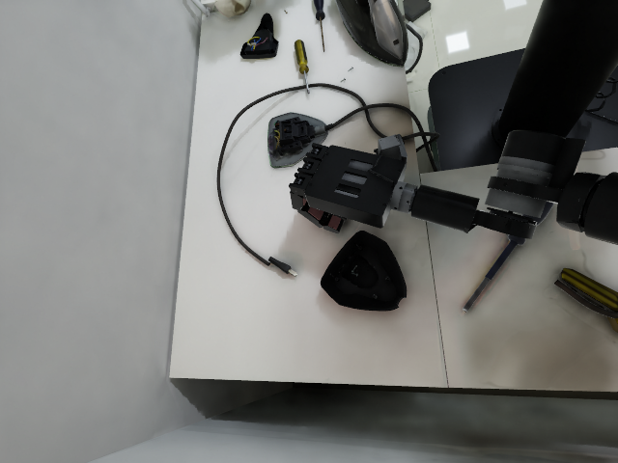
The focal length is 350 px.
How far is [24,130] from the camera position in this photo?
48.2cm

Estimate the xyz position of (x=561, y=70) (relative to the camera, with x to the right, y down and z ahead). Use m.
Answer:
(0.481, -0.306, 0.662)

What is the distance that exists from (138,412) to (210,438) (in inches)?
5.37

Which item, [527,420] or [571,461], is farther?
[527,420]

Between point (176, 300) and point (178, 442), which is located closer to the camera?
point (178, 442)

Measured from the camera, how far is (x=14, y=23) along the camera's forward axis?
1.593 ft

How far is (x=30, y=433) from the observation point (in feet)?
1.46

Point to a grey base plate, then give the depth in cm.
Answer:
(284, 128), 74.6 cm

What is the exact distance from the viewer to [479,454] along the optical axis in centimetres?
54.8

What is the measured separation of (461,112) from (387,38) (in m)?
0.44

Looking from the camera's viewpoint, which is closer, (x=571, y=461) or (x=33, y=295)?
(x=33, y=295)

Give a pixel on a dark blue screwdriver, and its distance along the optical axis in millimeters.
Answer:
(506,254), 561 millimeters

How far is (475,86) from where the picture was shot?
1.04 meters

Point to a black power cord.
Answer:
[358,97]

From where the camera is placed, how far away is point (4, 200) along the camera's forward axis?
44.7 cm

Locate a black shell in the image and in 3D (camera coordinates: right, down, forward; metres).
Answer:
(378,290), at (0.119, 0.103, 0.601)

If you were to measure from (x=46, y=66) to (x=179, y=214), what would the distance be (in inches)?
13.92

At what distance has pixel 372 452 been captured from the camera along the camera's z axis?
0.56m

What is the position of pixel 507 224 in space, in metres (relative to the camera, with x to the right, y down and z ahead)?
(0.257, -0.009, 0.450)

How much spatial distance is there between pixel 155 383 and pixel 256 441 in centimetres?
21.9

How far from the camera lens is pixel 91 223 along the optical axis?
0.57 metres
